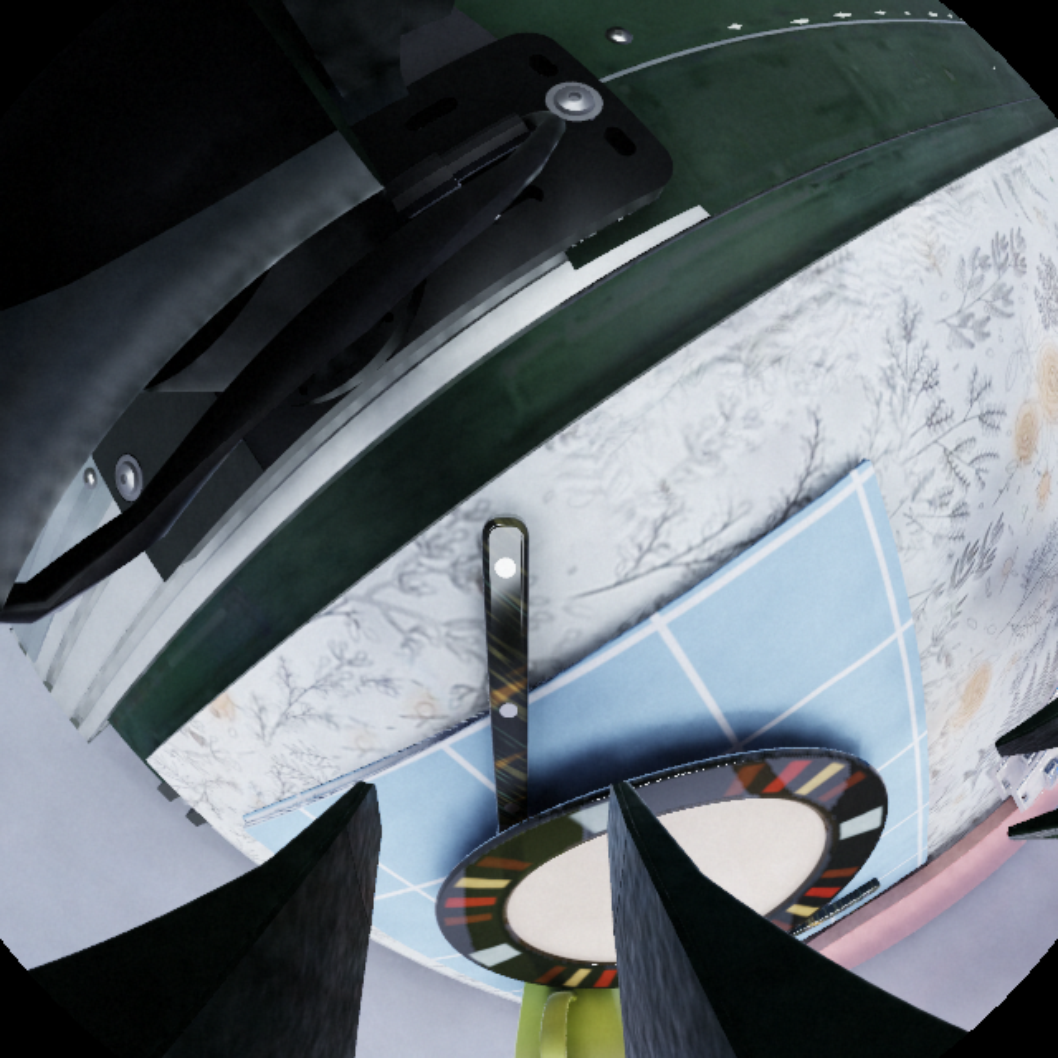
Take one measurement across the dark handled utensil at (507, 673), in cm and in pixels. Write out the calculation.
Actual size: about 1.2 cm
Endpoints: (488, 673), (528, 673)
Size in pixels = 528 - 488 = 40 px
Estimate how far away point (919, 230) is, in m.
0.101
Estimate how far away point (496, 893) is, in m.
0.151
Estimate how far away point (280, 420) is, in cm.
10.9
